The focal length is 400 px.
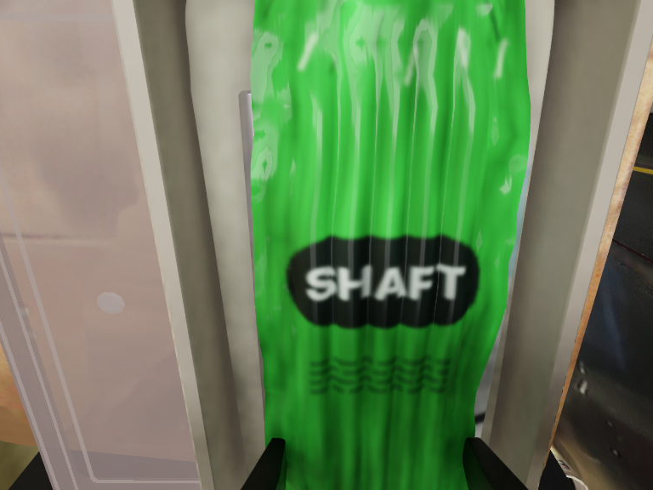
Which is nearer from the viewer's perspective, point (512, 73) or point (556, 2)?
point (512, 73)

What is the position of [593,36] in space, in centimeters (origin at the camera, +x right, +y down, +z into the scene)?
(6.3, -4.9, 9.3)

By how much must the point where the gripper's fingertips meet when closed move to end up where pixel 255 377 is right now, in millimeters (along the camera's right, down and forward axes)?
(-38, -16, 17)

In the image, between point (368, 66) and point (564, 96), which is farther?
point (564, 96)

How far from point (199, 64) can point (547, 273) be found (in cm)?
11.2

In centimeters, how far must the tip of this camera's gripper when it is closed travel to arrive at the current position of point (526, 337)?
6.1

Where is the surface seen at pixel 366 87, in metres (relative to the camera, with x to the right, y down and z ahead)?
(0.008, -0.032, 0.082)

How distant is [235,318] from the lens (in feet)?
0.430

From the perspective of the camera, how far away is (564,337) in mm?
110

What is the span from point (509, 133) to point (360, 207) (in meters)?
0.036

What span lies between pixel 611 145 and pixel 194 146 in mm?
105

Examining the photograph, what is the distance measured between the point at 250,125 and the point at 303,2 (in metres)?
0.032

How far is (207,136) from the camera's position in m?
0.109

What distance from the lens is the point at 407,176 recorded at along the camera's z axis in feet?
0.290

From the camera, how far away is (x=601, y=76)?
9.1 cm

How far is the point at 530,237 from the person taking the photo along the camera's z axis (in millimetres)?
122

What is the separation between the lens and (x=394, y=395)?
4.35 inches

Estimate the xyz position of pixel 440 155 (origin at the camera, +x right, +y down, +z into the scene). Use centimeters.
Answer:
(2.4, -1.9, 8.6)

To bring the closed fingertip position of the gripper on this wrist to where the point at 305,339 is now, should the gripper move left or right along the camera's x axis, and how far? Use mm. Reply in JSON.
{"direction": "left", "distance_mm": 18}

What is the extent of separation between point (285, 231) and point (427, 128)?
3.9cm

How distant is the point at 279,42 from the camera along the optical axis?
3.34 inches

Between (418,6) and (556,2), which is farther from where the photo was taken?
(556,2)

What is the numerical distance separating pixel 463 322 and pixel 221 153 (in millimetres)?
79

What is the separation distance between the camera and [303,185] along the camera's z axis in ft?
0.289
